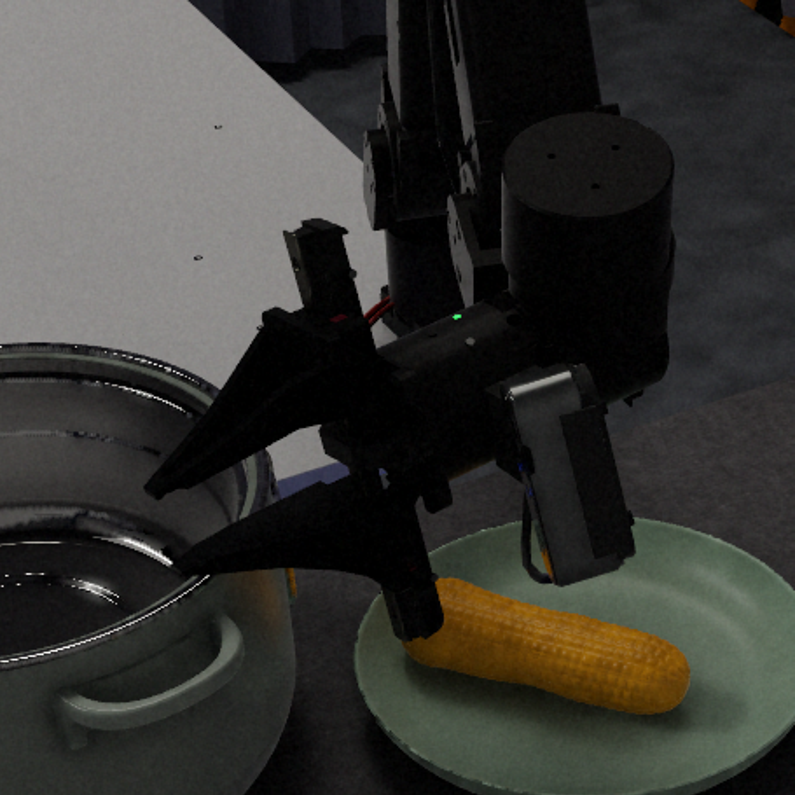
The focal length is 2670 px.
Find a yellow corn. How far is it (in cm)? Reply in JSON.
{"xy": [624, 675], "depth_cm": 113.2}
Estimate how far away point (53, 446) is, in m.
1.20
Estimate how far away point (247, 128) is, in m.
1.66
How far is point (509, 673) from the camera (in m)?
1.16
